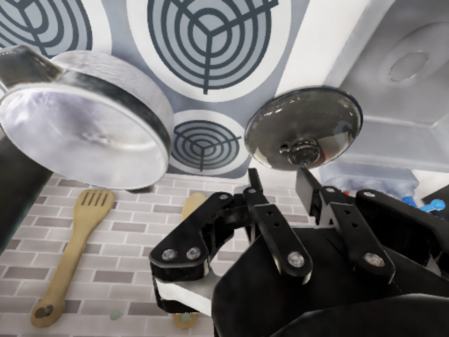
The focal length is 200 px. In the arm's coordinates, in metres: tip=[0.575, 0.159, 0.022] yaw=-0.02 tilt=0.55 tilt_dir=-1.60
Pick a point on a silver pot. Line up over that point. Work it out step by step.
Silver pot: pixel (118, 147)
Spot straight below the gripper: (268, 130)
Gap right in the picture ≈ -0.173 m
Gap up in the picture ≈ -0.034 m
Picture right, in the arm's axes = (cos(yaw), sin(yaw)) = (cos(-0.02), sin(-0.02)) = (1.000, -0.020)
Picture up, in the arm's axes = (-sin(yaw), cos(yaw)) = (0.020, 1.000)
Move = gap right * picture right + gap up * picture up = -0.173 * (1.000, -0.020) + (-0.034) * (0.020, 1.000) = (-0.174, -0.031) m
Target = tip + move = (0.575, 0.159) + (-0.174, -0.031) = (0.401, 0.128) m
Distance to move = sqrt((-0.174)^2 + (-0.031)^2) = 0.177 m
Lined up to begin with (within 0.02 m)? 0.177 >= 0.02, so no
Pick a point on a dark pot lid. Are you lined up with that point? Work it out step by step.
Dark pot lid: pixel (317, 121)
Spot straight below the gripper: (268, 130)
Gap right in the picture ≈ 0.044 m
Gap up in the picture ≈ 0.012 m
Picture right, in the arm's axes = (cos(yaw), sin(yaw)) = (cos(-0.02), sin(-0.02)) = (1.000, -0.020)
Picture up, in the arm's axes = (-sin(yaw), cos(yaw)) = (0.020, 1.000)
Move = gap right * picture right + gap up * picture up = 0.044 * (1.000, -0.020) + 0.012 * (0.020, 1.000) = (0.044, 0.011) m
Target = tip + move = (0.575, 0.159) + (0.044, 0.011) = (0.619, 0.170) m
Distance to move = sqrt(0.044^2 + 0.011^2) = 0.045 m
Lined up (within 0.02 m)? 0.045 >= 0.02, so no
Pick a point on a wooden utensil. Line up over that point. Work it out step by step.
Wooden utensil: pixel (84, 213)
Spot straight below the gripper: (268, 130)
Gap right in the picture ≈ -0.224 m
Gap up in the picture ≈ -0.091 m
Picture right, in the arm's axes = (cos(yaw), sin(yaw)) = (cos(-0.02), sin(-0.02)) = (1.000, -0.020)
Picture up, in the arm's axes = (-sin(yaw), cos(yaw)) = (0.020, 1.000)
Move = gap right * picture right + gap up * picture up = -0.224 * (1.000, -0.020) + (-0.091) * (0.020, 1.000) = (-0.226, -0.087) m
Target = tip + move = (0.575, 0.159) + (-0.226, -0.087) = (0.349, 0.072) m
Distance to move = sqrt((-0.226)^2 + (-0.087)^2) = 0.242 m
Lined up to begin with (within 0.02 m)? 0.242 >= 0.02, so no
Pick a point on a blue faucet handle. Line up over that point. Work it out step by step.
Blue faucet handle: pixel (428, 208)
Spot straight below the gripper: (268, 130)
Gap right in the picture ≈ 0.198 m
Gap up in the picture ≈ -0.096 m
Picture right, in the arm's axes = (cos(yaw), sin(yaw)) = (cos(-0.02), sin(-0.02)) = (1.000, -0.020)
Picture up, in the arm's axes = (-sin(yaw), cos(yaw)) = (0.020, 1.000)
Move = gap right * picture right + gap up * picture up = 0.198 * (1.000, -0.020) + (-0.096) * (0.020, 1.000) = (0.196, -0.100) m
Target = tip + move = (0.575, 0.159) + (0.196, -0.100) = (0.771, 0.059) m
Distance to move = sqrt(0.196^2 + (-0.100)^2) = 0.220 m
Lined up to begin with (within 0.02 m)? 0.220 >= 0.02, so no
